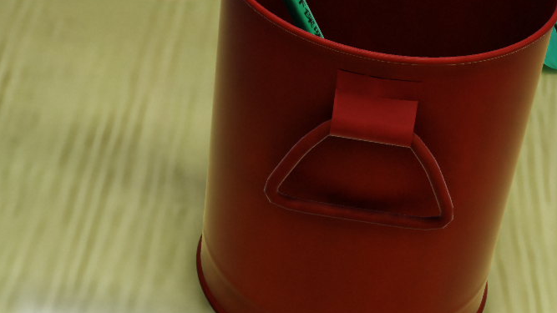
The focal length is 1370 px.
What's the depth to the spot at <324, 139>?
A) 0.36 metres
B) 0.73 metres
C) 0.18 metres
A)
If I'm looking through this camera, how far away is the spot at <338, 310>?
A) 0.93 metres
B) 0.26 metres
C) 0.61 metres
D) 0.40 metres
D)
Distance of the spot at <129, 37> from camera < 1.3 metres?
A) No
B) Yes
B)
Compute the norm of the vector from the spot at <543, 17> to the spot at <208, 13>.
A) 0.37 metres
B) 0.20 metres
B)
